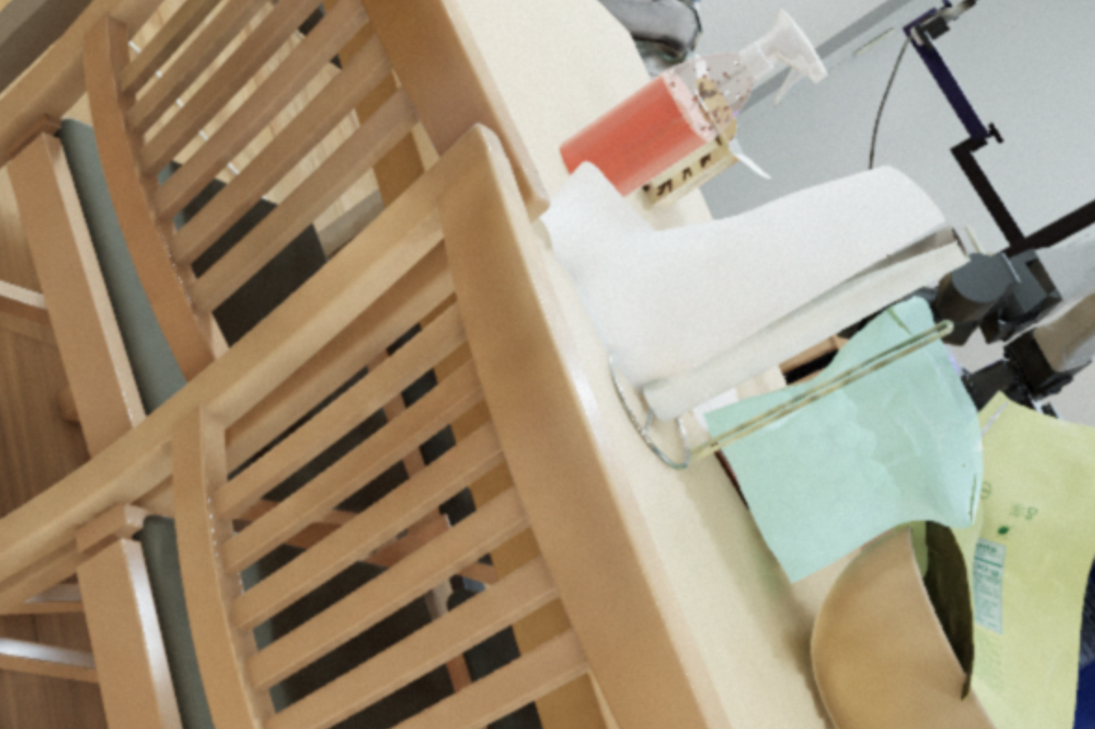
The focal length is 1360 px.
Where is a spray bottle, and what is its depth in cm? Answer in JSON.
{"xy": [712, 84], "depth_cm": 129.2}
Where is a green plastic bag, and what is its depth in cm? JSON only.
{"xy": [802, 475], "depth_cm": 122.1}
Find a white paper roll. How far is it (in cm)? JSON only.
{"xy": [638, 285], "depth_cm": 119.2}
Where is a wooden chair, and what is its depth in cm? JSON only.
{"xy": [214, 253], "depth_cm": 141.3}
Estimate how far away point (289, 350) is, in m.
0.995
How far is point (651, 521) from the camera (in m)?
1.077
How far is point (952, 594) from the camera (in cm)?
112.8
